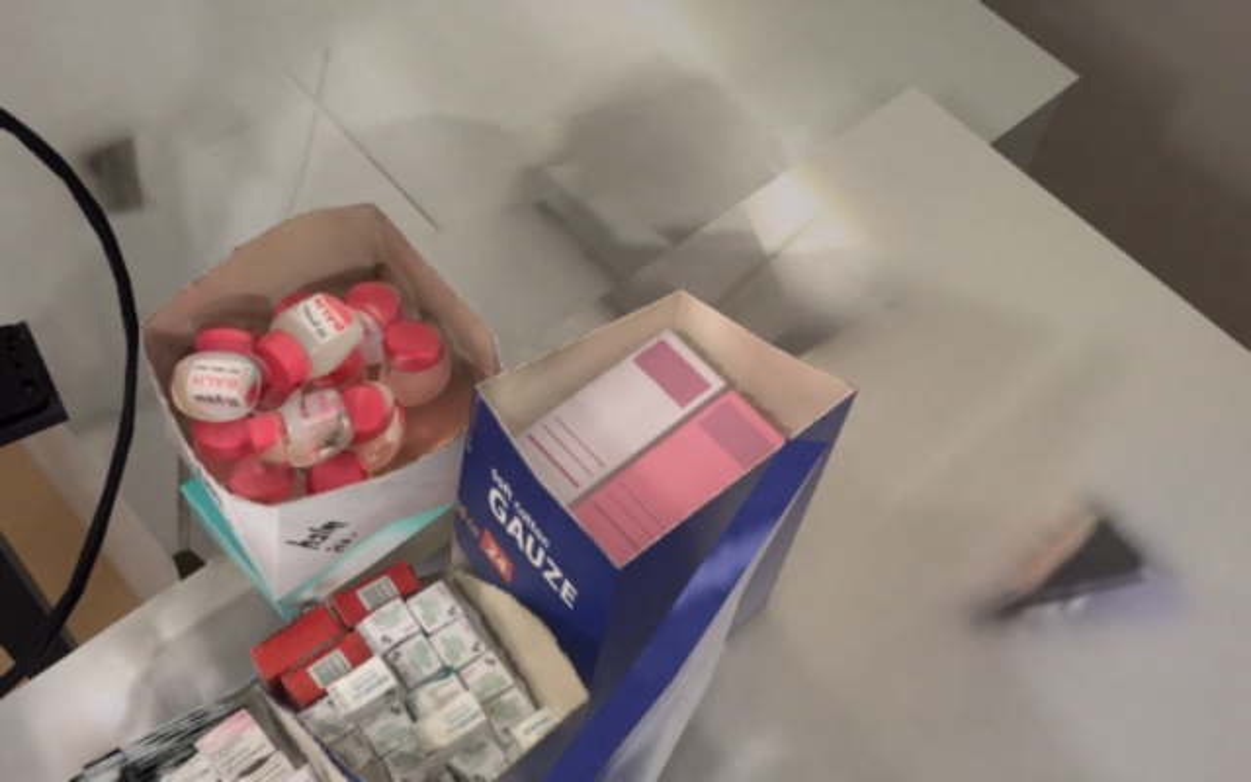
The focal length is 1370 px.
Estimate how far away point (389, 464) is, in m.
0.768
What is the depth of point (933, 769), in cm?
83.0
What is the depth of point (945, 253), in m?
1.042
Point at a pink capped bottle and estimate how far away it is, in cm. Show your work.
Pixel: (319, 339)
Edges: (293, 305), (345, 357)
Span in pixels = sqrt((345 - 293)^2 + (357 - 305)^2) = 74 px
True span: about 3.9 cm
Depth = focal length * true span / span in pixels = 1370 * 3.9 / 74 = 72.2 cm
